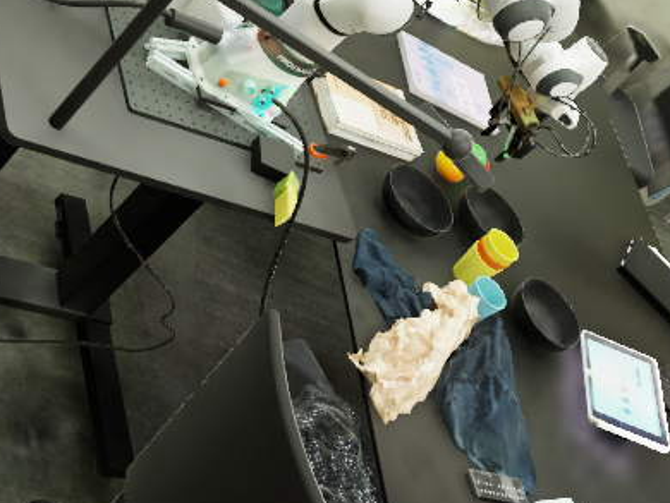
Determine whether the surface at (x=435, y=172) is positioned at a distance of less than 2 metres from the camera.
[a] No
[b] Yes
a
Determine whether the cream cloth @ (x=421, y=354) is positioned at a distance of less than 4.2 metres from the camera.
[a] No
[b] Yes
b
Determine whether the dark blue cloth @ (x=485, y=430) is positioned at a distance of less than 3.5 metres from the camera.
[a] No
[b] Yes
b
